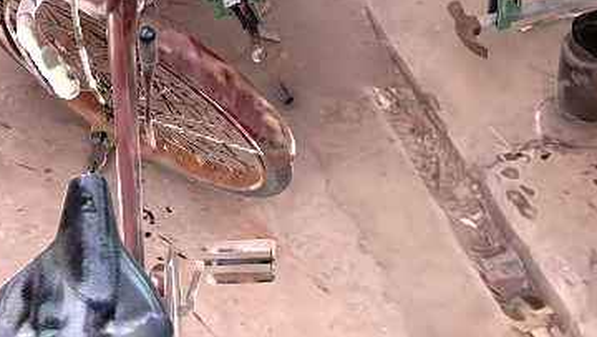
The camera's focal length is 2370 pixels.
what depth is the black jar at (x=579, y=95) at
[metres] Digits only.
3.98
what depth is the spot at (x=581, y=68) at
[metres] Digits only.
3.94
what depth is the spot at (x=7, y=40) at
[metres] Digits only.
3.88
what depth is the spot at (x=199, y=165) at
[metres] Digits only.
3.94
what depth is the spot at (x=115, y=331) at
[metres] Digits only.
2.83
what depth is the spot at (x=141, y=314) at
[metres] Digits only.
2.84
